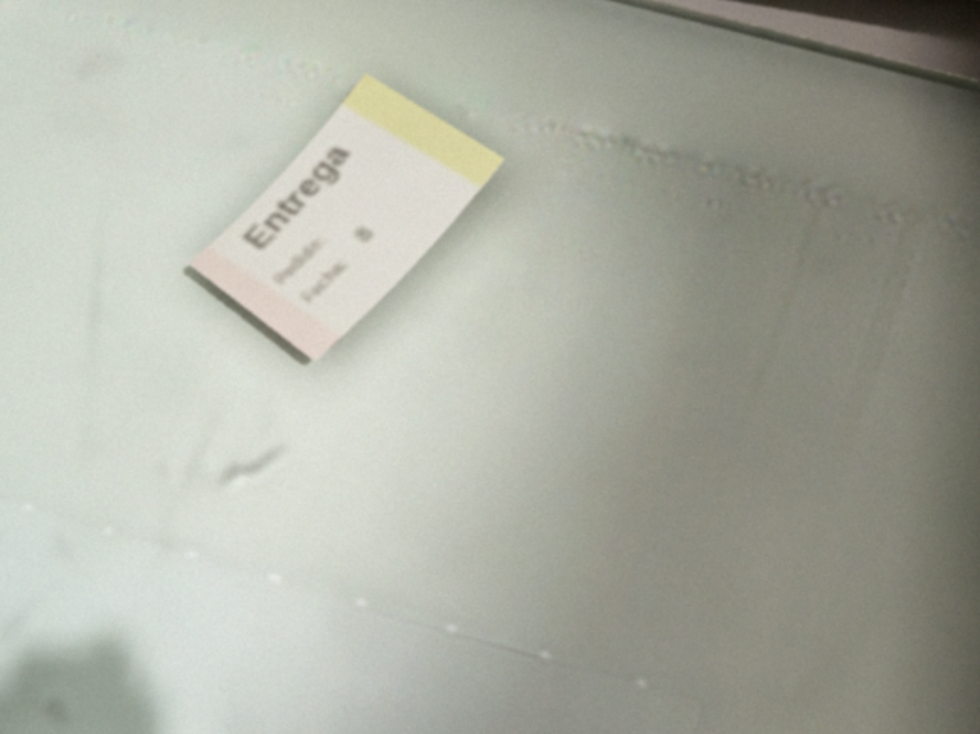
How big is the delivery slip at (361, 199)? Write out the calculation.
Real span ≈ 5.8 cm
Opposite edges: (255, 314), (438, 117)
Apparent span = √((438 - 255)² + (314 - 117)²) = 269 px
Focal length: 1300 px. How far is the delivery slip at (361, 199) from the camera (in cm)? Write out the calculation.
Depth = focal length × real span / apparent span = 1300 × 5.8 / 269 = 28.0 cm
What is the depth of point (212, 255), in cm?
26.8
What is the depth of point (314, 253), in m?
0.267
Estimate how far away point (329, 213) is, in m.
0.271
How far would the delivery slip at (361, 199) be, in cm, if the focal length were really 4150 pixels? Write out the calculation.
Depth = focal length × real span / apparent span = 4150 × 5.8 / 269 = 89.5 cm
